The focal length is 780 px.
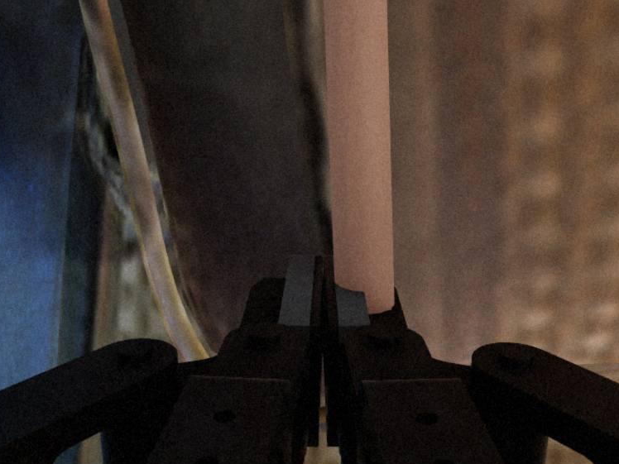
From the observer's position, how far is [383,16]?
0.131 meters

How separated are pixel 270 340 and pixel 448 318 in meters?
0.073

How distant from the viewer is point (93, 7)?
7.50 inches

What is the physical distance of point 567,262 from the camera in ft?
0.530

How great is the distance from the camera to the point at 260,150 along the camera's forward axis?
0.592ft

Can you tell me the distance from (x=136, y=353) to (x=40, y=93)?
0.670 feet

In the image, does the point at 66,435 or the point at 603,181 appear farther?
the point at 603,181

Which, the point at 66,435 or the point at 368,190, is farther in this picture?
the point at 368,190

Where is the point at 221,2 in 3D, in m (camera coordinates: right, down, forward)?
(-0.019, -0.049, 0.170)

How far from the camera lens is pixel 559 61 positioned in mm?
142

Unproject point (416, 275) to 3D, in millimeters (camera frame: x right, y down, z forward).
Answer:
(23, 9, 168)

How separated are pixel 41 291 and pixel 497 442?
0.228 m

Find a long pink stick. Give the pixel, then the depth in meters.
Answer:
[365,194], 0.134 meters

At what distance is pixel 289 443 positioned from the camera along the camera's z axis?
0.319 feet

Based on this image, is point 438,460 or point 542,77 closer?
point 438,460

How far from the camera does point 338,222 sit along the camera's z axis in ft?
0.447

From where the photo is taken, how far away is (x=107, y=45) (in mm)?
194

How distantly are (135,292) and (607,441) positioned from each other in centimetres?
22.6
